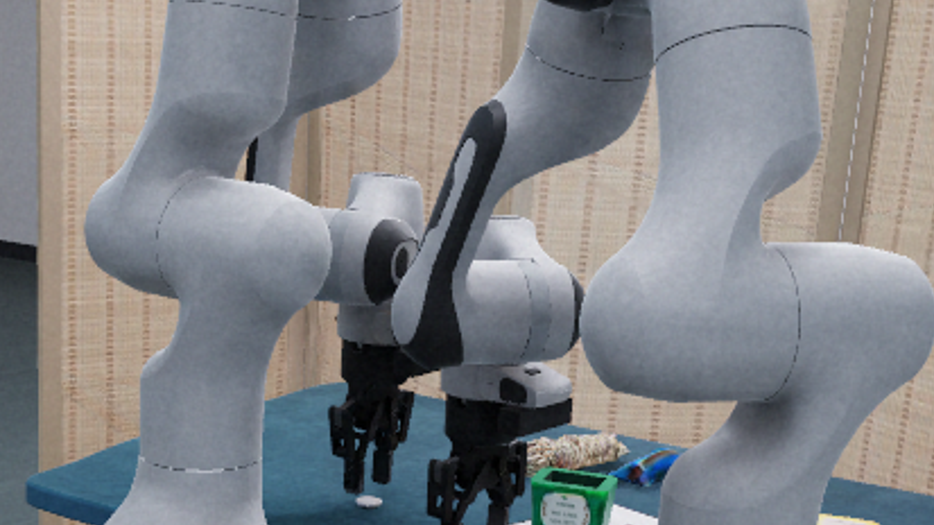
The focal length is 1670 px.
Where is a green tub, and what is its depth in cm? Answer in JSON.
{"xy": [580, 498], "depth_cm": 174.9}
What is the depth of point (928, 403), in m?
2.230
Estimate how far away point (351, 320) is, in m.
1.784
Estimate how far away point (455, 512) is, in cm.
167.8
